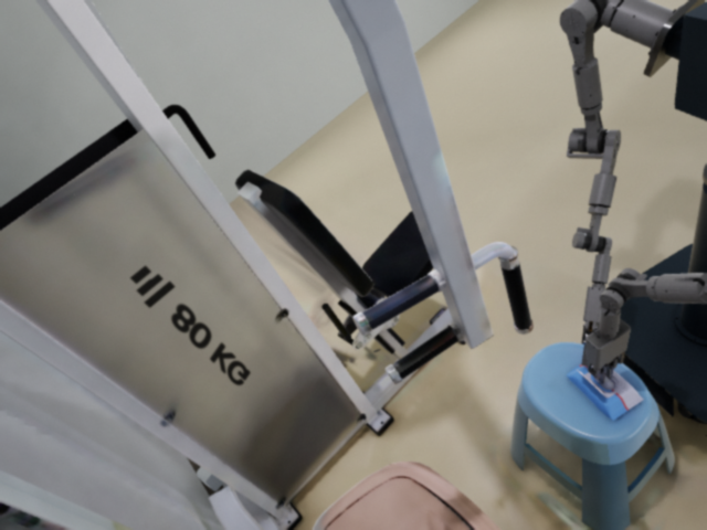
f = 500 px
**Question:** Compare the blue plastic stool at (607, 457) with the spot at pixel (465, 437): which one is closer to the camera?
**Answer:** In the comparison between the blue plastic stool at (607, 457) and the spot at pixel (465, 437), the closer to the camera is the blue plastic stool at (607, 457).

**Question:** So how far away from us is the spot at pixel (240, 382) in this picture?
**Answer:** In camera coordinates, the spot at pixel (240, 382) has a depth of 4.8 ft.

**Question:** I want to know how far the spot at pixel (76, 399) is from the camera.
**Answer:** From the viewpoint of this photo, the spot at pixel (76, 399) is 5.4 ft away.

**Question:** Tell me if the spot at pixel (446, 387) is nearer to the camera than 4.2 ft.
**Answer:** nope

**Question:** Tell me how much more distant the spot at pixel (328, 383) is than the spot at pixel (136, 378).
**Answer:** Behind the spot at pixel (136, 378), at a greater camera distance, sits the spot at pixel (328, 383), by 1.6 ft.

